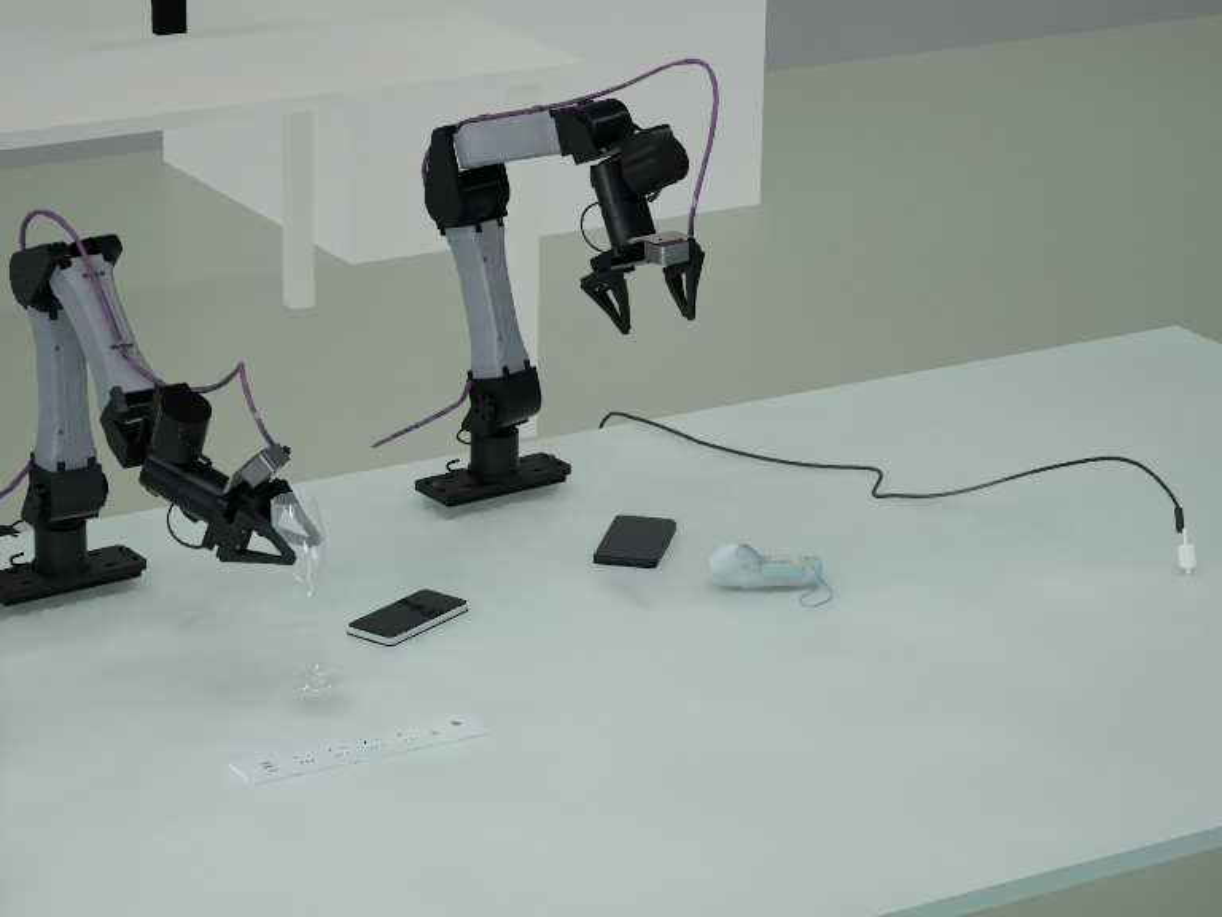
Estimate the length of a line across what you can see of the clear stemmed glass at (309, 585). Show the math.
Physical size ≈ 22.2 cm
Endpoints: (299, 490), (321, 690)
Size in the image = √((321 − 299)² + (690 − 490)²) = 201 px
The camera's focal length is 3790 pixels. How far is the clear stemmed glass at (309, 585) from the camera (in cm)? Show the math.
Distance from the camera = focal length × physical size ÷ size in the image = 3790 × 22.2 ÷ 201 = 418.6 cm
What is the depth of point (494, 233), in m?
4.751
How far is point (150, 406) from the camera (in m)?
4.172
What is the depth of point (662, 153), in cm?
449.9
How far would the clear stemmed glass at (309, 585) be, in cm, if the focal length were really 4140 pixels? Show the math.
Distance from the camera = focal length × physical size ÷ size in the image = 4140 × 22.2 ÷ 201 = 457.3 cm
